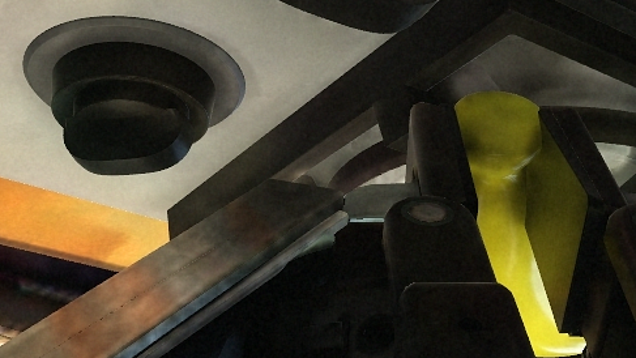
### I want to know how far point (167, 331) is from the camera. Report lengths in millimeters.
101 millimetres

### Range to point (290, 71)? Report lengths in millimeters.
213 millimetres

### How far off is point (462, 329) from whoever took this picture? Report lengths in millimeters.
101 millimetres

### How far into the scene is the stove knob at (120, 106), counting from the camera? Report lengths in millimeters.
204 millimetres

### What depth would a depth sensor at the camera report for point (143, 335)? Report lengths in millimeters.
98 millimetres

